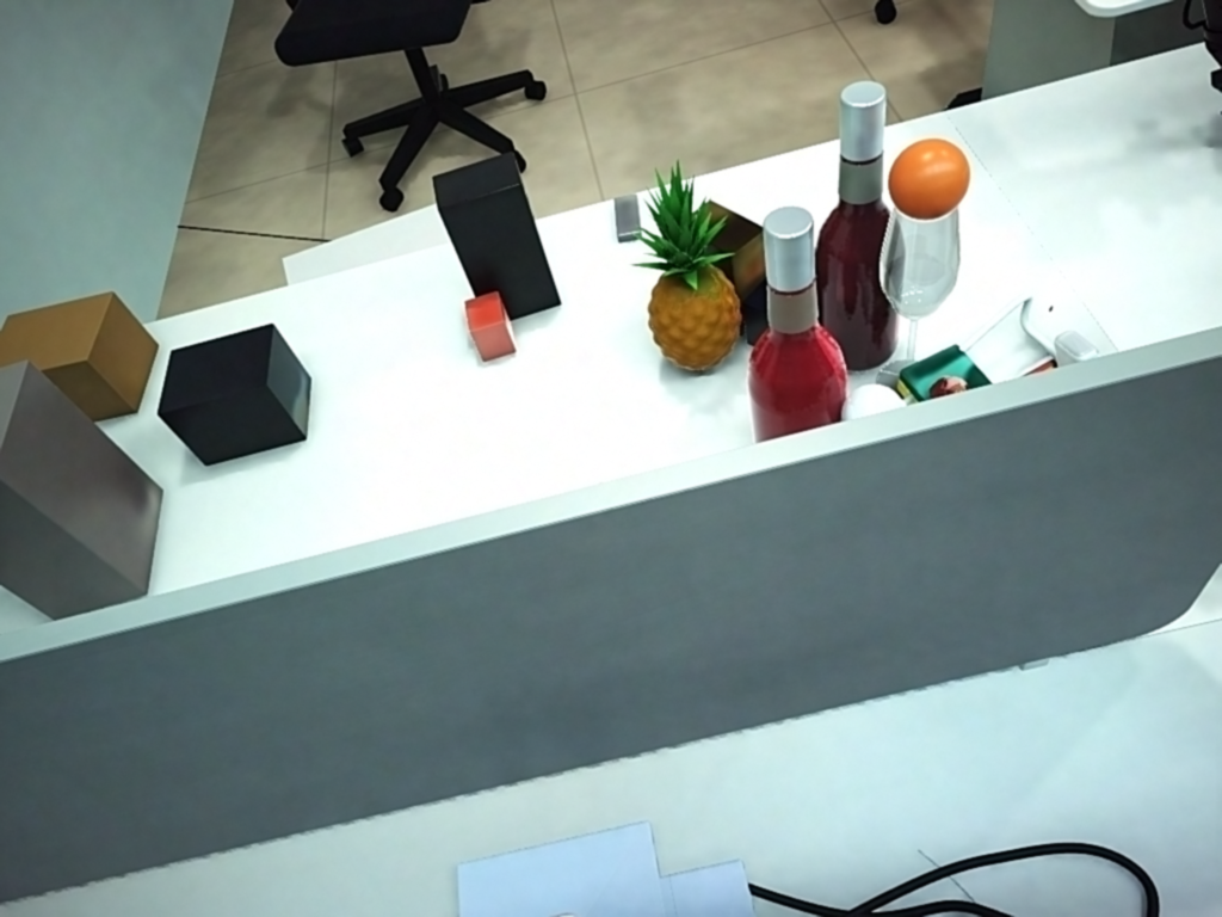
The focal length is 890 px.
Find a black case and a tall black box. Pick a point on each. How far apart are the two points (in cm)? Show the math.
Black case: pixel (201, 391), depth: about 92.1 cm
Tall black box: pixel (466, 208), depth: about 90.2 cm
Offset in the image plane: about 33.3 cm
Depth offset = 92.1 - 90.2 = 1.9 cm
Total distance = sqrt(offset in the image plane^2 + depth offset^2) = sqrt(33.3^2 + 1.9^2) = 33.4 cm
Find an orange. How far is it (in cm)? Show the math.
Location: (930, 188)
Edges: (929, 138), (929, 219)
Size in pixels = 219 - 138 = 81 px
Real size: about 5.8 cm
Distance from the camera = focal length * real size / size in pixels = 890 * 5.8 / 81 = 63.7 cm
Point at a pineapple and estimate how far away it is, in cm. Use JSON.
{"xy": [705, 317], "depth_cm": 83.7}
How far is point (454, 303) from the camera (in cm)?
106.8
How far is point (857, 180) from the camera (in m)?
0.724
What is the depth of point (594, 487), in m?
0.429
